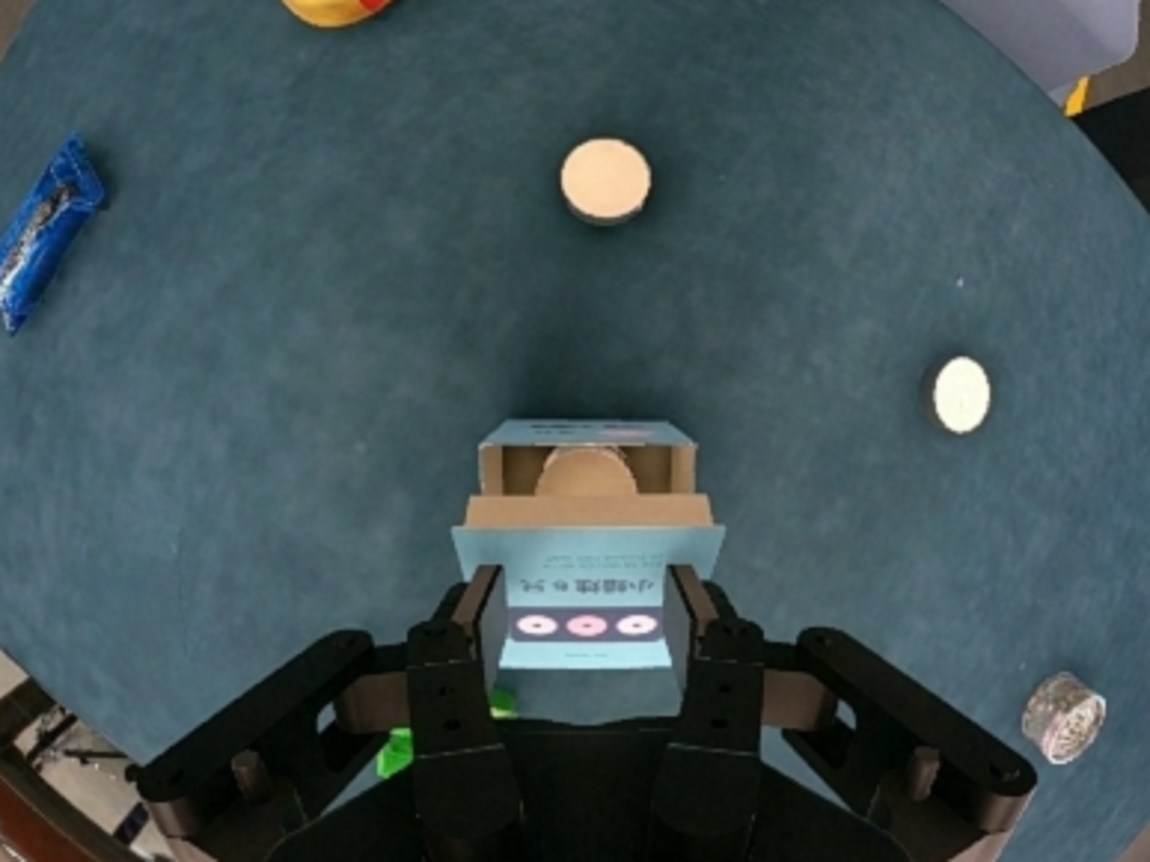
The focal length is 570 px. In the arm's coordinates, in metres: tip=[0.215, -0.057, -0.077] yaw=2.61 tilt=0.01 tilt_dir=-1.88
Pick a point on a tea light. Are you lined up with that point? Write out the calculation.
Tea light: pixel (949, 393)
Where the gripper would land: (585, 586)
Gap right in the picture ≈ 0.180 m
Gap up in the picture ≈ 0.056 m
Picture right, in the arm's axes = (cos(yaw), sin(yaw)) = (cos(2.61), sin(2.61)) = (-0.862, 0.507)
Picture up, in the arm's axes = (-sin(yaw), cos(yaw)) = (-0.507, -0.862)
Move = gap right × picture right + gap up × picture up = 0.180 × (-0.862, 0.507) + 0.056 × (-0.507, -0.862) = (-0.184, 0.043) m
New position = tip + move = (0.215, -0.057) + (-0.184, 0.043) = (0.031, -0.014) m
Length of the move = √((-0.184)² + 0.043²) = 0.189 m
Lined up (within 0.02 m)? 0.189 ≥ 0.02, so no
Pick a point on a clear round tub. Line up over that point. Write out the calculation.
Clear round tub: pixel (1038, 720)
Where the gripper would land: (585, 586)
Gap right in the picture ≈ 0.316 m
Gap up in the picture ≈ -0.157 m
Picture right, in the arm's axes = (cos(yaw), sin(yaw)) = (cos(2.61), sin(2.61)) = (-0.862, 0.507)
Picture up, in the arm's axes = (-sin(yaw), cos(yaw)) = (-0.507, -0.862)
Move = gap right × picture right + gap up × picture up = 0.316 × (-0.862, 0.507) + (-0.157) × (-0.507, -0.862) = (-0.193, 0.296) m
New position = tip + move = (0.215, -0.057) + (-0.193, 0.296) = (0.022, 0.239) m
Length of the move = √((-0.193)² + 0.296²) = 0.353 m
Lined up already (within 0.02 m)? 0.353 ≥ 0.02, so no
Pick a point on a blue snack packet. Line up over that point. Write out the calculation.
Blue snack packet: pixel (31, 233)
Where the gripper would land: (585, 586)
Gap right in the picture ≈ -0.317 m
Gap up in the picture ≈ 0.171 m
Picture right, in the arm's axes = (cos(yaw), sin(yaw)) = (cos(2.61), sin(2.61)) = (-0.862, 0.507)
Picture up, in the arm's axes = (-sin(yaw), cos(yaw)) = (-0.507, -0.862)
Move = gap right × picture right + gap up × picture up = -0.317 × (-0.862, 0.507) + 0.171 × (-0.507, -0.862) = (0.187, -0.308) m
New position = tip + move = (0.215, -0.057) + (0.187, -0.308) = (0.402, -0.365) m
Length of the move = √(0.187² + (-0.308)²) = 0.360 m
Lined up already (within 0.02 m)? 0.360 ≥ 0.02, so no
